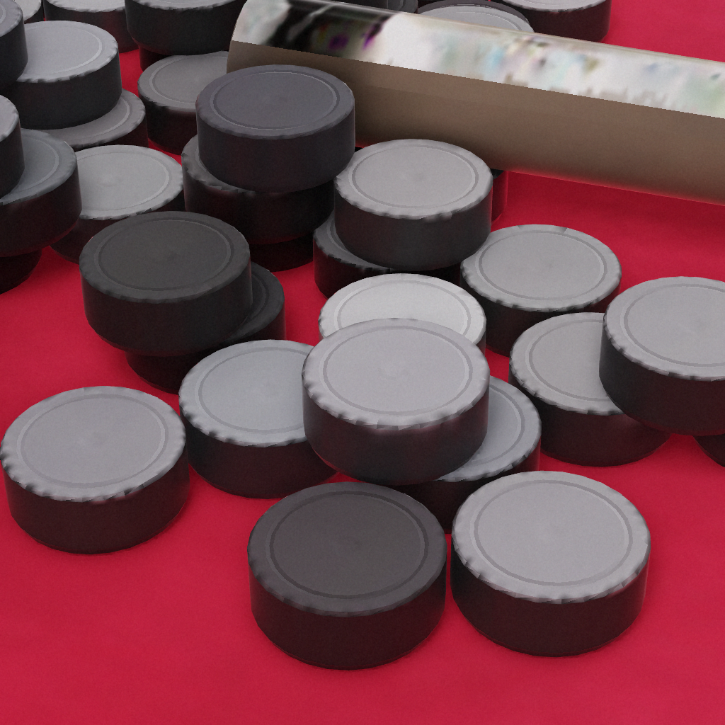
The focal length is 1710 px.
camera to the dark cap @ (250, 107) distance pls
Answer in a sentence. Its depth is about 36.9 centimeters.
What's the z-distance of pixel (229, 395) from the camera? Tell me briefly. Roughly 33.1 centimeters.
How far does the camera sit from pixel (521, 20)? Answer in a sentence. It's about 43.6 centimeters away.
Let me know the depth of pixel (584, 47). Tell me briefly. 38.2 centimeters from the camera.
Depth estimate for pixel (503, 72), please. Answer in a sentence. Pixel (503, 72) sits about 38.0 centimeters away.
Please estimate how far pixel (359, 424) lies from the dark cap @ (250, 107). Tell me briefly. Close to 9.8 centimeters.
